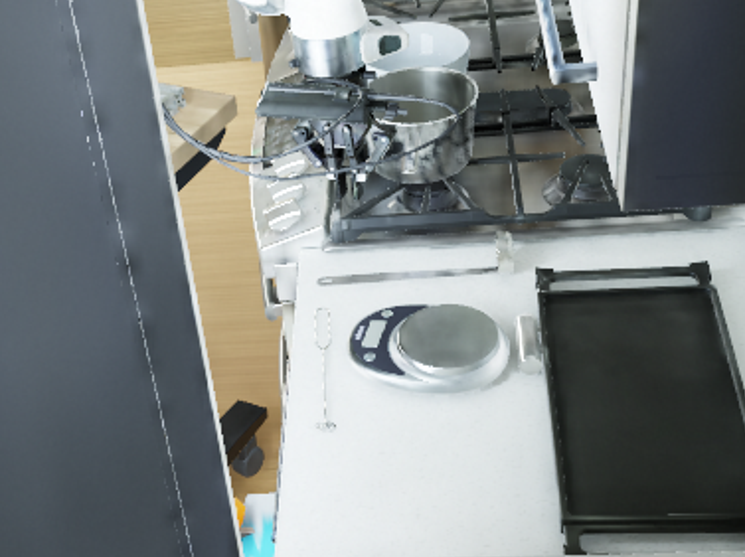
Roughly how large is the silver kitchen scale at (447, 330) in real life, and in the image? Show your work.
Real size ≈ 20.2 cm
Edge pixels: (346, 349), (509, 349)
Size in the image = 509 - 346 = 163 px
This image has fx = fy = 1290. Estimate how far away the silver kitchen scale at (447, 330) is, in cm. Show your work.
Depth = focal length · real size / size in the image = 1290 · 20.2 / 163 = 159.9 cm
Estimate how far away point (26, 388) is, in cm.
112.4
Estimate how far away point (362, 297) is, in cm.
175.3
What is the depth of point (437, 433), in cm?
153.2
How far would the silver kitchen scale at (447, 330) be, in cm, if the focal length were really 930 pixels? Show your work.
Depth = focal length · real size / size in the image = 930 · 20.2 / 163 = 115.3 cm
